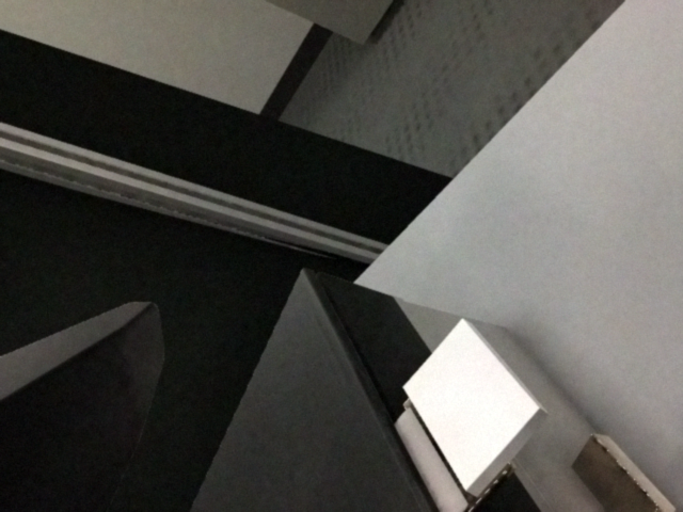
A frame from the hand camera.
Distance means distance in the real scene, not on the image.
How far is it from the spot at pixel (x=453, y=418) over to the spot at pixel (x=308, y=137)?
Estimated: 57.2 centimeters.
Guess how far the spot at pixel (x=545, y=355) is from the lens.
Roughly 33.5 centimeters.
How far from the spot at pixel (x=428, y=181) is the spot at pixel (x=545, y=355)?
My estimate is 48.8 centimeters.
